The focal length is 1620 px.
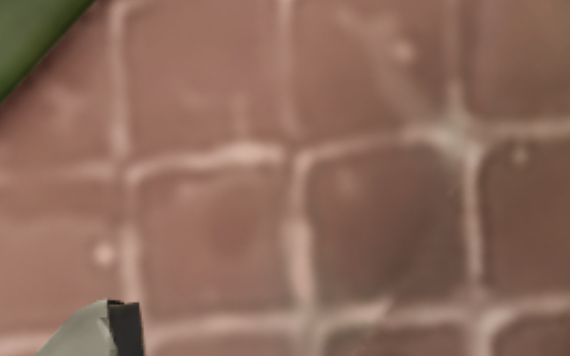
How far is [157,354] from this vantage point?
22.2 cm

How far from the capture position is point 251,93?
219mm

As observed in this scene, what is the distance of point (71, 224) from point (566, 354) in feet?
0.227

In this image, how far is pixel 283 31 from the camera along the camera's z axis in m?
0.219

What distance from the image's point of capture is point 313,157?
0.219 meters

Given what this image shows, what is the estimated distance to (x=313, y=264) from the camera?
21.9 cm

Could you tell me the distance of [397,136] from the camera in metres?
0.217

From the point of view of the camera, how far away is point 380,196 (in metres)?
0.218

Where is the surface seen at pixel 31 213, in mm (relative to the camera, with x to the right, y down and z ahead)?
(-34, 5, 223)

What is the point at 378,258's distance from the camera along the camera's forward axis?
0.218 metres

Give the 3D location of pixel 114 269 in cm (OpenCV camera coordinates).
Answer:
(-2.3, 1.2, 22.2)

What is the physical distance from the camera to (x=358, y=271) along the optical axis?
218 millimetres

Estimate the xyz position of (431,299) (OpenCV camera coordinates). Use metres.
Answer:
(0.020, 0.016, 0.217)
